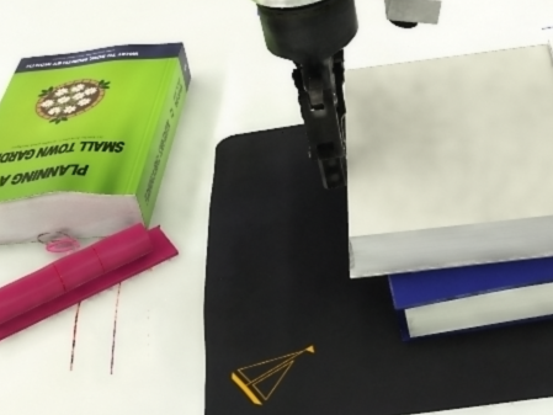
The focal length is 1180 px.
Along the camera's viewing axis, pixel x=4, y=144 is 111 cm out.
The distance from the camera to the blue book at x=541, y=297 comes out to 86 cm.
Seen from the camera, the green book at x=70, y=175 lies at a depth of 103 cm.
The distance from the camera to pixel x=6, y=301 is 96 cm.
Of pixel x=149, y=101 and pixel x=198, y=24, the one sitting further away is pixel x=198, y=24.
Depth-wise, of pixel x=383, y=324 and pixel x=134, y=8, the nearer is pixel x=383, y=324.
Measured from the camera, pixel x=429, y=389 is 84 cm away.
